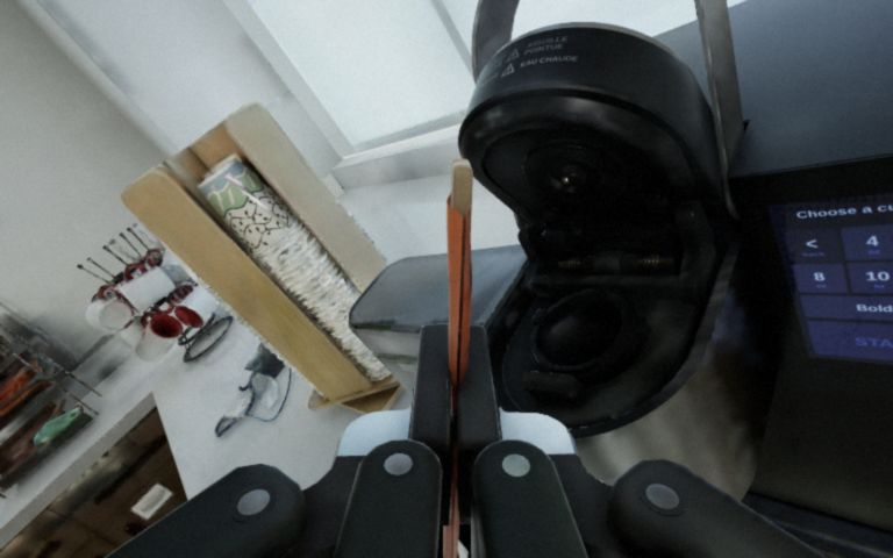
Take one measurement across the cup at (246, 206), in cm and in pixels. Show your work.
Real size ≈ 7.1 cm
Endpoints: (225, 223), (268, 189)
Size in the image = √((268 − 225)² + (223 − 189)²) = 55 px
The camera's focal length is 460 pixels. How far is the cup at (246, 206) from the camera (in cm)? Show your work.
Depth = focal length × real size ÷ size in the image = 460 × 7.1 ÷ 55 = 59.4 cm
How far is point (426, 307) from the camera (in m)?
0.468
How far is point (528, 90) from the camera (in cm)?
17.8
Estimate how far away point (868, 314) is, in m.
0.200
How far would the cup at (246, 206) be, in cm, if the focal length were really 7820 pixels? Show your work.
Depth = focal length × real size ÷ size in the image = 7820 × 7.1 ÷ 55 = 1009.5 cm
